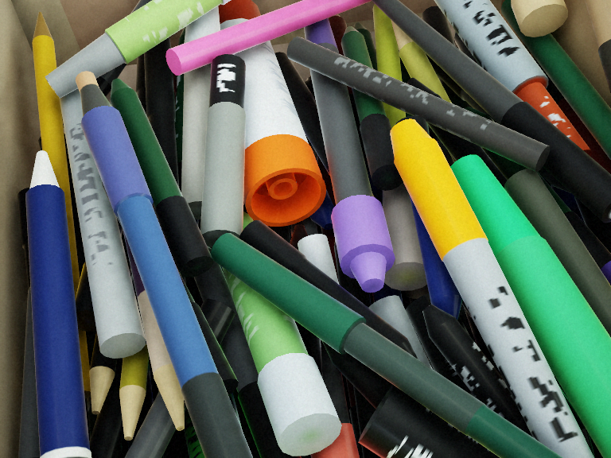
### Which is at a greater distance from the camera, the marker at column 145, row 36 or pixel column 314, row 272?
the marker at column 145, row 36

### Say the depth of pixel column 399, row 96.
25.2 cm

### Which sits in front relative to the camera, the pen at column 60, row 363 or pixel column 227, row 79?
the pen at column 60, row 363

